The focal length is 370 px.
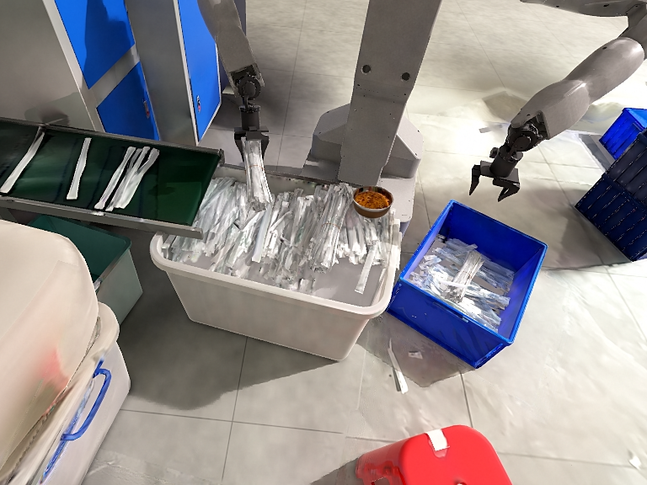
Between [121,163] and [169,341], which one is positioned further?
[169,341]

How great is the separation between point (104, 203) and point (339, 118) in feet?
3.337

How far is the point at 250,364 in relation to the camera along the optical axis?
4.257ft

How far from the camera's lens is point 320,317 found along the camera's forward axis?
1.098m

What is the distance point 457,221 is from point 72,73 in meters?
1.564

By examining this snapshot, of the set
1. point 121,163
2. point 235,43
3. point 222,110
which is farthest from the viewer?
point 222,110

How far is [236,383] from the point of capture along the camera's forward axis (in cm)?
124.8

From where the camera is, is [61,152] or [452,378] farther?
[452,378]

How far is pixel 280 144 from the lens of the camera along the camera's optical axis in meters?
2.129

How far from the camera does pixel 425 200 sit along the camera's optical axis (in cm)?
197.0

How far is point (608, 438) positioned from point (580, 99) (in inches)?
44.23

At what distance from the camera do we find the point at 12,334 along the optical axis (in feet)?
2.070

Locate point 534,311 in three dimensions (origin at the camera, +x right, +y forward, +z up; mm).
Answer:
(872, 1612, -290)

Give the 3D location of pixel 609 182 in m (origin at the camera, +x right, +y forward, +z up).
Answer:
(1.370, 1.896, 0.291)

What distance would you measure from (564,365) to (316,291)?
103.0 centimetres

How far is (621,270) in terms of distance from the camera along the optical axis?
6.001ft

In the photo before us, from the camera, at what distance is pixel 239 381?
125.3 centimetres
